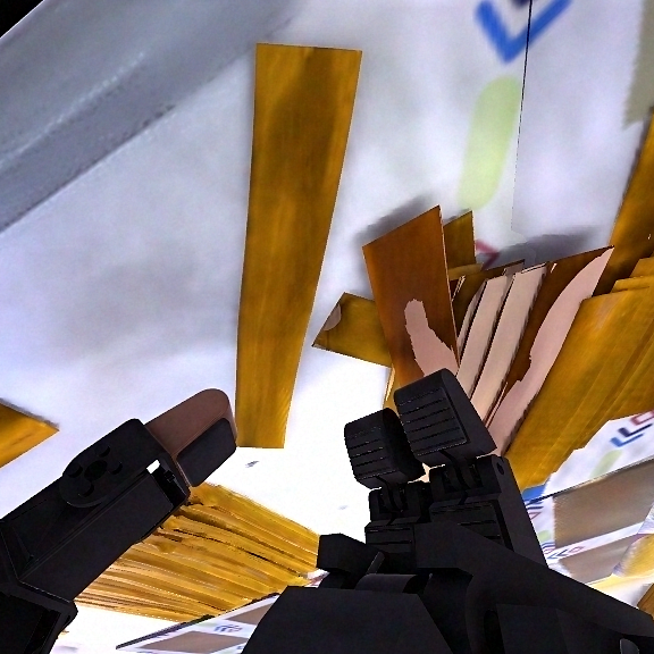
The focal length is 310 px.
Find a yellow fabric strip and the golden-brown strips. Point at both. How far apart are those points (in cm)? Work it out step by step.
Yellow fabric strip: at (295, 109), depth ≈ 10.0 cm
Golden-brown strips: at (148, 609), depth ≈ 33.7 cm
Gap in the image plane ≈ 40.6 cm
Depth gap = 33.7 − 10.0 = 23.7 cm
Total distance = √(gap in the image plane² + depth gap²) = √(40.6² + 23.7²) = 47.0 cm
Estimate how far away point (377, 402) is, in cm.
19.7
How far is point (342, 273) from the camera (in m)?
0.141
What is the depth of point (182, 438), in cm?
10.8
